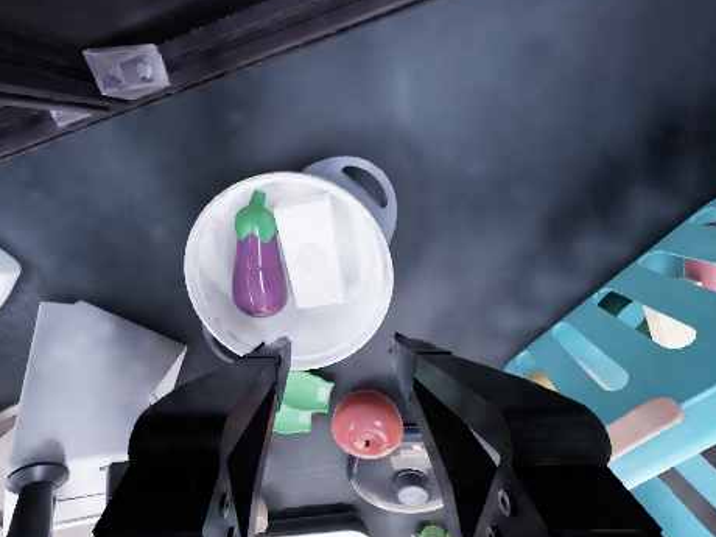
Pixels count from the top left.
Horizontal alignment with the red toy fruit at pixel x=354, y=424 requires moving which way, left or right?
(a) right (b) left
a
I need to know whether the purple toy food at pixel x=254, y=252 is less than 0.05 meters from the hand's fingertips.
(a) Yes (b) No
b
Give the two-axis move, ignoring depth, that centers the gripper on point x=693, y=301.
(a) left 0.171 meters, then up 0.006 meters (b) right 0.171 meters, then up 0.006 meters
b
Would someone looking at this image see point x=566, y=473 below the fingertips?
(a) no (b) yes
b
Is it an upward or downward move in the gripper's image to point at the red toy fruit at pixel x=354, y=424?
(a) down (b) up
a
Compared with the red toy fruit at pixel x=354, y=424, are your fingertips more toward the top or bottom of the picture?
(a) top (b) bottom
a
